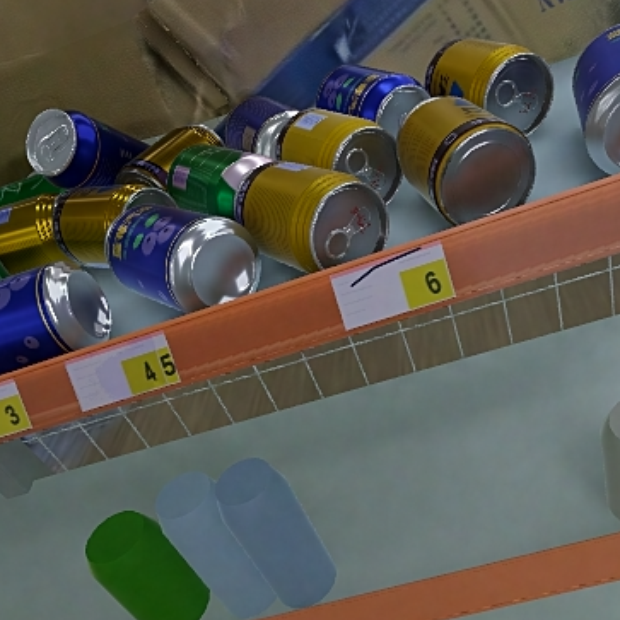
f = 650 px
Let me know the depth of the spot at column 456, row 48. Reply in plain English.
Relative to the camera, the spot at column 456, row 48 sits at a depth of 51.9 cm.
Length of the straight line joining the blue can at column 159, row 260 and the gold can at column 448, row 169? Reply in plain English.
From the blue can at column 159, row 260 to the gold can at column 448, row 169 it is 18.2 cm.
How far does the spot at column 451, row 212 lie from the point of view of this shot? Reply in plain English.
The estimated depth of the spot at column 451, row 212 from the camera is 39.9 cm.
Find the distance between the spot at column 308, row 69 and the camera. Reply in plain English.
The spot at column 308, row 69 sits 62.1 cm from the camera.
I want to know how far the spot at column 31, row 301 is from the spot at column 456, row 48. Reply in plain English.
The 3D distance between the spot at column 31, row 301 and the spot at column 456, row 48 comes to 36.1 cm.
What is the distance between the camera and the gold can at column 448, row 169? Reply in plain English.
The estimated depth of the gold can at column 448, row 169 from the camera is 38.5 cm.
